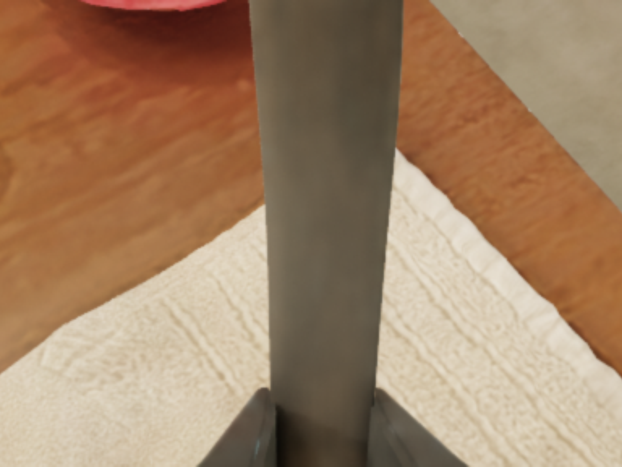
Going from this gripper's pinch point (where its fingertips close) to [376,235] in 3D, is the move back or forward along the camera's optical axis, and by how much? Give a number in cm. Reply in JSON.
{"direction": "back", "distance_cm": 2.9}

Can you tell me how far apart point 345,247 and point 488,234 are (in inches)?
9.02

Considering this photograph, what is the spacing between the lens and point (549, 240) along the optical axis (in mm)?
317

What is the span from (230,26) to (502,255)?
0.510ft

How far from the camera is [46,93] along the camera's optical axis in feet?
1.147

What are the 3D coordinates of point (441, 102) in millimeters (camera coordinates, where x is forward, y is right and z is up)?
(347, 54, 54)

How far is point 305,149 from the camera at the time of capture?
90 millimetres

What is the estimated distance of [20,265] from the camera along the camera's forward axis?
31.2 centimetres

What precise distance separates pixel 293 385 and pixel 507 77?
1.272 meters

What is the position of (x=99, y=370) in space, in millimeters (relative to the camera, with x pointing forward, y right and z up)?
(284, -73, -47)

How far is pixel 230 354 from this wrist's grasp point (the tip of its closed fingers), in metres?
0.167

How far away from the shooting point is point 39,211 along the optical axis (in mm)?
323

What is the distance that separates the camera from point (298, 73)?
0.083 meters

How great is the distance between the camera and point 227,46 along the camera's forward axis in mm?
361

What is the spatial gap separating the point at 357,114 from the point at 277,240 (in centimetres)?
2.1

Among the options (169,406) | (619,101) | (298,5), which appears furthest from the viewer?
(619,101)

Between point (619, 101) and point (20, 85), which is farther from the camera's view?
point (619, 101)

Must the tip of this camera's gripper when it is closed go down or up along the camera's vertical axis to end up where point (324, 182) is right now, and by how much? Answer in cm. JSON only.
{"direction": "up", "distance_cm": 3.2}

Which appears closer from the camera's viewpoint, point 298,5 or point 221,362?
point 298,5

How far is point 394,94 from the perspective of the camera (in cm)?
8.4

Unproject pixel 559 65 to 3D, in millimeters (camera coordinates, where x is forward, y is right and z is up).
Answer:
(1326, 394, 266)

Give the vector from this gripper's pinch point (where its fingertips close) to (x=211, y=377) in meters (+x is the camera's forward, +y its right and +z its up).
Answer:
(0.160, -0.035, -0.023)

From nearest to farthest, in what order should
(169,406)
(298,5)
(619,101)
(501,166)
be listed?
(298,5) < (169,406) < (501,166) < (619,101)

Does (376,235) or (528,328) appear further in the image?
(528,328)

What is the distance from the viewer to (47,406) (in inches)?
10.73

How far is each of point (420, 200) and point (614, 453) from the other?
0.112m

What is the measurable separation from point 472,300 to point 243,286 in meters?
0.083
